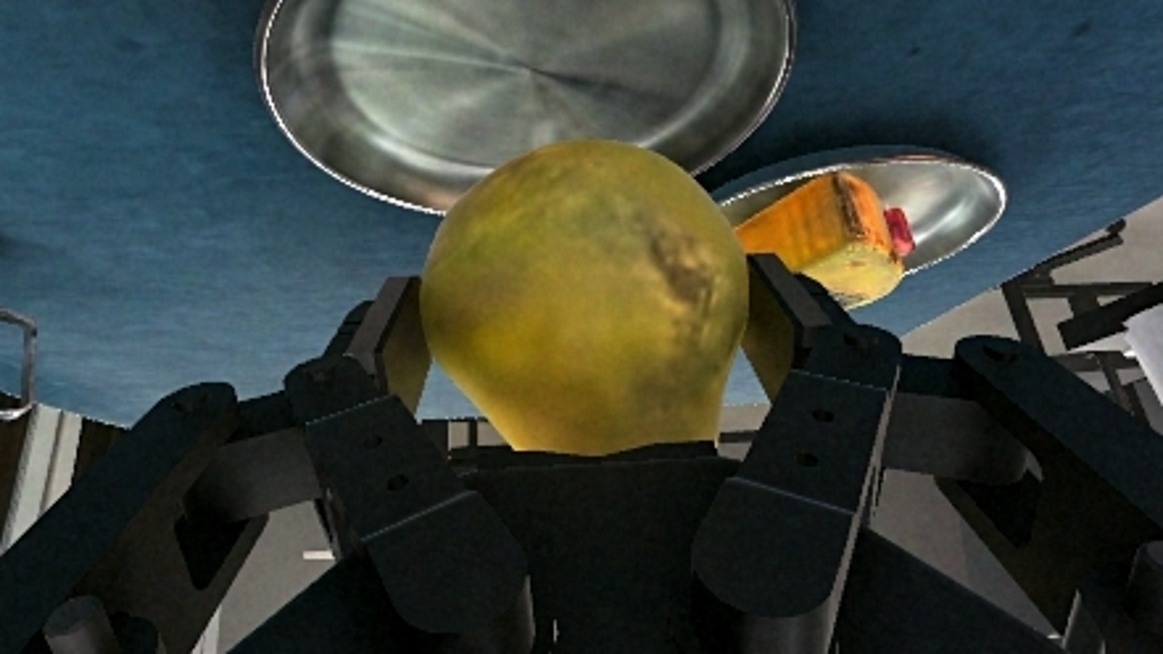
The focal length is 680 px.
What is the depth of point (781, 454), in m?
0.075
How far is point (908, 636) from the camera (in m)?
0.060
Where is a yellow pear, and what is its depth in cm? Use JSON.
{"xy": [547, 304], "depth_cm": 12.5}
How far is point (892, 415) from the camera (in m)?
0.103
